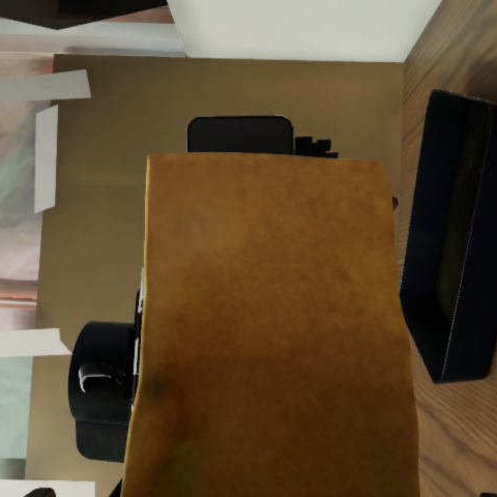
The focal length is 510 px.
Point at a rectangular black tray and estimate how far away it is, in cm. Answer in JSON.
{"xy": [445, 313], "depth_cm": 59.2}
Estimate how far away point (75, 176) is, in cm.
89.5
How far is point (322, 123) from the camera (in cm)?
87.6
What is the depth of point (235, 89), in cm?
88.8
